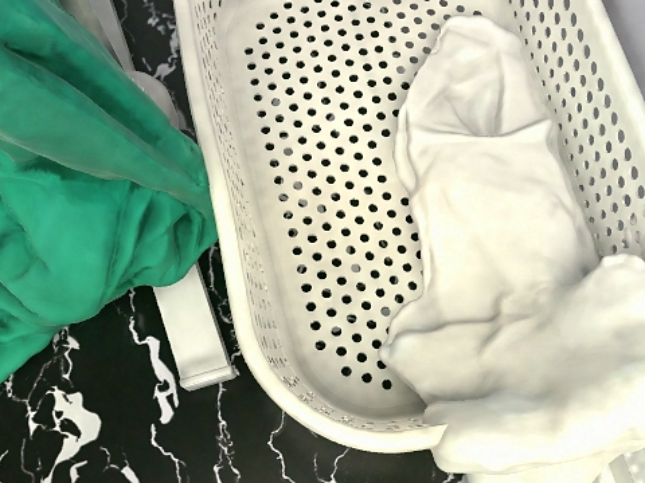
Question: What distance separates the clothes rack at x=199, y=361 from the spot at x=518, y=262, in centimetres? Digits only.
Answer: 19.2

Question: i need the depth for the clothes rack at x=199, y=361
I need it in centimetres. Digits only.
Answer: 45.6

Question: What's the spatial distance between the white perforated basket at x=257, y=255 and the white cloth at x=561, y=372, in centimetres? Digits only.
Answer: 17.8

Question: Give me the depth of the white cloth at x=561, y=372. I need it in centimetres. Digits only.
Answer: 39.5

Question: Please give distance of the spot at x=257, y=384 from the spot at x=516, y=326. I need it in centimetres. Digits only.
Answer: 15.5

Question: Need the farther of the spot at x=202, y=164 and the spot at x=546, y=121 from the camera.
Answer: spot at x=546, y=121

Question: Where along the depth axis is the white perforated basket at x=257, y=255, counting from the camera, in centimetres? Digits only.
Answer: 45.8

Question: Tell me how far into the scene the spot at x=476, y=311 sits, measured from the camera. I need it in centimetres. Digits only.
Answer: 46.8

